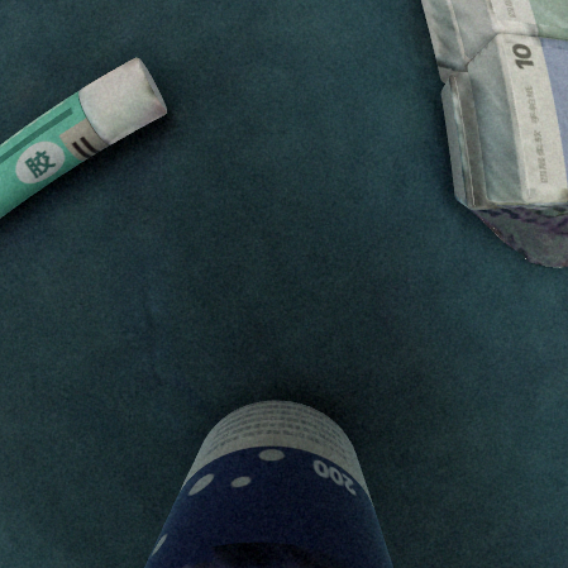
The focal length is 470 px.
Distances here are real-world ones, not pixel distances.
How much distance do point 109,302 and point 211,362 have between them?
1.86 inches

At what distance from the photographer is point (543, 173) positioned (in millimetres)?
120

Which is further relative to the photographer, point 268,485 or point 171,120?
point 171,120

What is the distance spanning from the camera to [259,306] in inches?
6.92

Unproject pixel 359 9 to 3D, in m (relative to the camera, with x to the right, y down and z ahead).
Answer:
(0.029, -0.114, 0.170)

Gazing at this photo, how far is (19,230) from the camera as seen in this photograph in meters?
0.176

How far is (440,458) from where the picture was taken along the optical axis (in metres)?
0.177

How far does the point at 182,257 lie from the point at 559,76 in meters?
0.145

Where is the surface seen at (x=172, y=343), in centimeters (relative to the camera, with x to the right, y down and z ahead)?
(-4.3, 2.2, 17.7)

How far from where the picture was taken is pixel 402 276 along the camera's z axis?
0.174 m

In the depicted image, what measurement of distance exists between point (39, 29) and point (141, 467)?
0.652ft

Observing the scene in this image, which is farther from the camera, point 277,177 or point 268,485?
point 277,177

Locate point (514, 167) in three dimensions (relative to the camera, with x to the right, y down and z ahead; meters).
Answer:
(0.066, -0.036, 0.124)

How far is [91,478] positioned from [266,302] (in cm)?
10.8

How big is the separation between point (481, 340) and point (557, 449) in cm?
6.6

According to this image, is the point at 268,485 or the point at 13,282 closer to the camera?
the point at 268,485

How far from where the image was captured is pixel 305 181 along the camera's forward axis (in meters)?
0.174

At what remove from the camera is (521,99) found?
0.391 ft

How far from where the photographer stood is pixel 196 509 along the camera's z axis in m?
0.094

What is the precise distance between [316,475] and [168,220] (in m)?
0.111

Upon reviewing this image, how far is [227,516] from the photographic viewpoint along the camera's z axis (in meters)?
0.085
